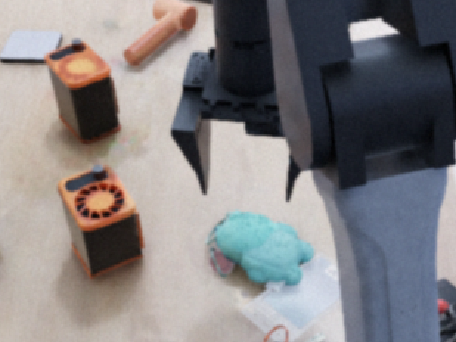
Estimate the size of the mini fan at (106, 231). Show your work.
True size ≈ 10.5 cm
Endpoints: (81, 172), (121, 265)
Size in pixels = sqrt((121 - 81)^2 + (265 - 172)^2) = 101 px
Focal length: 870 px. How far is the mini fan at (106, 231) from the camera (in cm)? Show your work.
Distance from the camera = focal length * true size / size in pixels = 870 * 10.5 / 101 = 90.4 cm
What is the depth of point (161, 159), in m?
1.045
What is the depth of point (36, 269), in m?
0.925
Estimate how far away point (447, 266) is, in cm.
94.0
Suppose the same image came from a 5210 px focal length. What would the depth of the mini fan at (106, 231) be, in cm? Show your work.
Distance from the camera = focal length * true size / size in pixels = 5210 * 10.5 / 101 = 541.6 cm
